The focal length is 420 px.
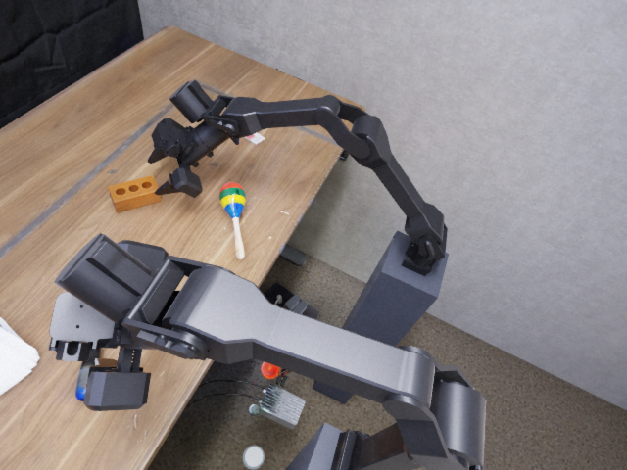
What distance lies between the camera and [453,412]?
1.227ft

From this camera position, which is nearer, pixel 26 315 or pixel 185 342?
pixel 185 342

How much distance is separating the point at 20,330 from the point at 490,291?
1.549m

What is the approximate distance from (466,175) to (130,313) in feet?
4.043

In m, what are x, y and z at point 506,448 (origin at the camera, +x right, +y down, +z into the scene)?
(0.757, 0.842, 1.647)

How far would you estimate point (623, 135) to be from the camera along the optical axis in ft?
3.587

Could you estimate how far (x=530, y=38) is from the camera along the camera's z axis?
40.57 inches

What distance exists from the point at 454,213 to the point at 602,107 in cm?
54.6

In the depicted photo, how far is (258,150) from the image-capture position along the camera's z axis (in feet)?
3.709

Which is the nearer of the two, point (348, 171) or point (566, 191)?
point (566, 191)

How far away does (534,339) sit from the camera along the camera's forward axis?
176.9 centimetres

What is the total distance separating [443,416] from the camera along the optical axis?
37.5cm

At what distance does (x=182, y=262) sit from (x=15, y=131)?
0.904 m

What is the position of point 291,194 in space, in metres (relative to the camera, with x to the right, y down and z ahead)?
(-0.056, -0.103, 1.057)

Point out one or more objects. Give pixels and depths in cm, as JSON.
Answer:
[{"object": "multicoloured maraca", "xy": [235, 195], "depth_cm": 94.6}, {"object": "brown block", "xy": [136, 190], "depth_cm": 94.6}]

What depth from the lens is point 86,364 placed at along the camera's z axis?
696 millimetres

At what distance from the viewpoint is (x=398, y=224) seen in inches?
64.56

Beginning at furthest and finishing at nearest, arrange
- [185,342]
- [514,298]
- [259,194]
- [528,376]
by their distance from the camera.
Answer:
1. [528,376]
2. [514,298]
3. [259,194]
4. [185,342]
